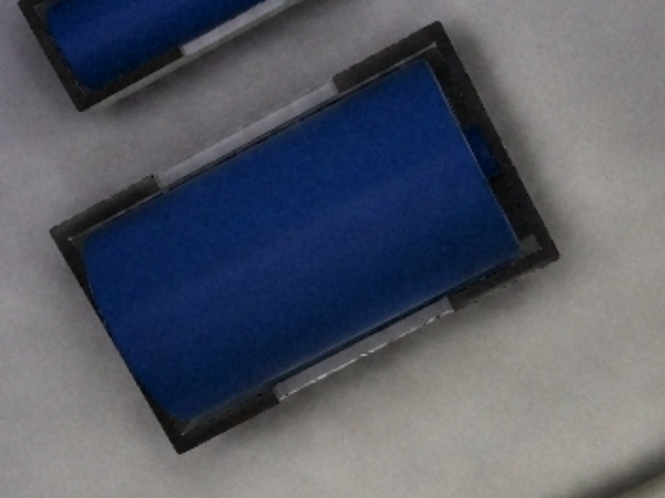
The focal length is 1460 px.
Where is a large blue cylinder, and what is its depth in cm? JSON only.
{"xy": [326, 194], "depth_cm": 20.6}
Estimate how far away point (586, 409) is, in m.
0.244
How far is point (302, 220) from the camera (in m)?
0.206
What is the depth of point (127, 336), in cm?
20.9
